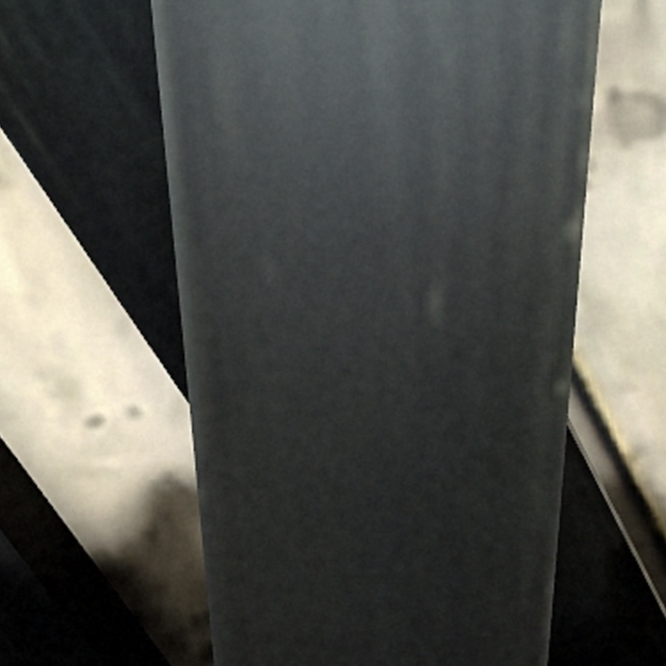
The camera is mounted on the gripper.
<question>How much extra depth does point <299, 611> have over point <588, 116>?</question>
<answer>about 29 millimeters</answer>
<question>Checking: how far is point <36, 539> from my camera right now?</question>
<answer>about 162 millimeters</answer>
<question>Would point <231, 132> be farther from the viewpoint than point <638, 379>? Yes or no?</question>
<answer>no</answer>
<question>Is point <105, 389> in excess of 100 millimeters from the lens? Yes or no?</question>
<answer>yes</answer>
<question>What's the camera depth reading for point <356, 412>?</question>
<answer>about 106 millimeters</answer>
